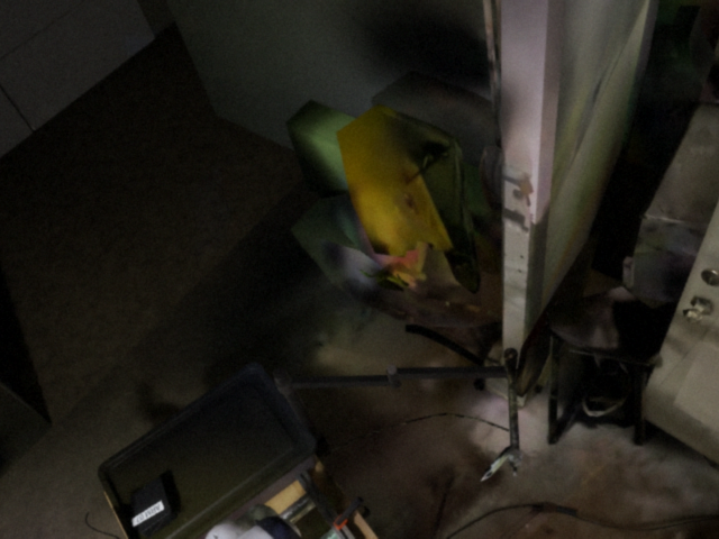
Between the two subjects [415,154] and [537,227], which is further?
[415,154]

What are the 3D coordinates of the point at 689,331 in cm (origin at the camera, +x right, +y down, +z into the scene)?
(103.7, 19.6, 211.9)

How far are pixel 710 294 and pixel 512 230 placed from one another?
0.59 metres

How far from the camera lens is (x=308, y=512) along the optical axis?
2.08m

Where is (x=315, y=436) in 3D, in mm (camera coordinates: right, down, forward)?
(-139, 523, 2144)

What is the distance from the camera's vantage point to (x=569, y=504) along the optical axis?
2701mm

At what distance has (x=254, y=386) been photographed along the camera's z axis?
2197 mm

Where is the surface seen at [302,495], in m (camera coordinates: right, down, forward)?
(-0.171, 0.686, 2.074)

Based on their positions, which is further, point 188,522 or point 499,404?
point 499,404

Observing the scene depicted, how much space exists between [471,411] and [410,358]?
38.7cm

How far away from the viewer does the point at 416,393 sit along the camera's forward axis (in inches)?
122.06

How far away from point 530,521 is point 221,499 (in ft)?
4.34

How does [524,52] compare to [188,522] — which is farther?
[188,522]

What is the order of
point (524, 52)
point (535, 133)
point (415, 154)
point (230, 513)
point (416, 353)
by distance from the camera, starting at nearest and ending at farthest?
point (524, 52)
point (535, 133)
point (230, 513)
point (415, 154)
point (416, 353)

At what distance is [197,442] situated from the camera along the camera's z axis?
211.4 centimetres

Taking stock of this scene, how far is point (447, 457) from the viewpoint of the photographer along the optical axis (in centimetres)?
290.0

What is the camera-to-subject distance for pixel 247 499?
1973 millimetres

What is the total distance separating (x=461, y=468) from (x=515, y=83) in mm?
1771

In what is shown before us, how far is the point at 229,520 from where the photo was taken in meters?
1.44

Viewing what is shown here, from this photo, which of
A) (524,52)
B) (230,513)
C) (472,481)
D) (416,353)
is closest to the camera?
(524,52)

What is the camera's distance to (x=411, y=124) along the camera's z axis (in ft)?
8.28

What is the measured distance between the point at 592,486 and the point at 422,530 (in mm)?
706

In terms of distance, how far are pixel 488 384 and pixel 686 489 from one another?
0.88m
